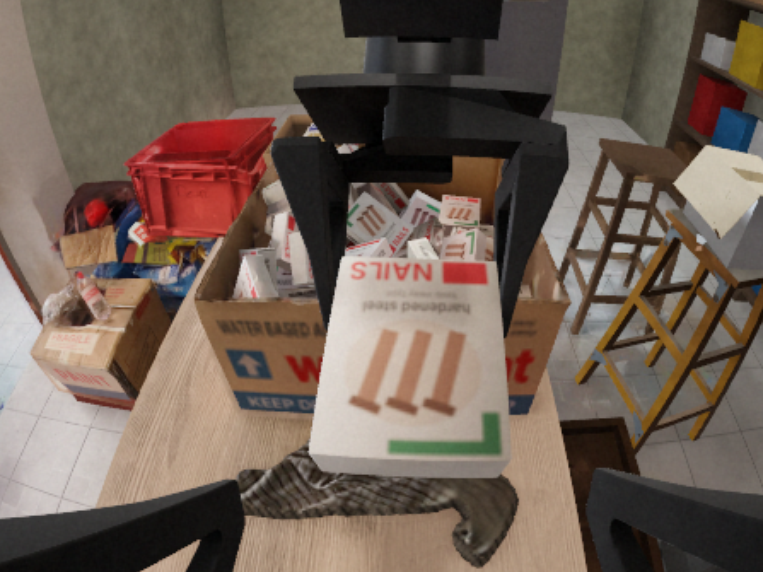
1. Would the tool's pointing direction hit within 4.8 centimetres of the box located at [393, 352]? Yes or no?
yes
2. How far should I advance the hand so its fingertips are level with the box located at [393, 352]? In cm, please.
6.6 centimetres
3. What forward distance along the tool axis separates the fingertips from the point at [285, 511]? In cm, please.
32.2 centimetres
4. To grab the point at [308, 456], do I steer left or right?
left
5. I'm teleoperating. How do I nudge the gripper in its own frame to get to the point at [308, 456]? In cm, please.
12.8 centimetres left, then 20.7 centimetres down, then 37.8 centimetres forward
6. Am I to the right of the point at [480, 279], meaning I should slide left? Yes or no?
no
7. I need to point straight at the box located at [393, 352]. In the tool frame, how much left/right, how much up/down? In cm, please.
0.8 centimetres left, then 2.0 centimetres up
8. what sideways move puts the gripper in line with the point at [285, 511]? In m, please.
0.147 metres left
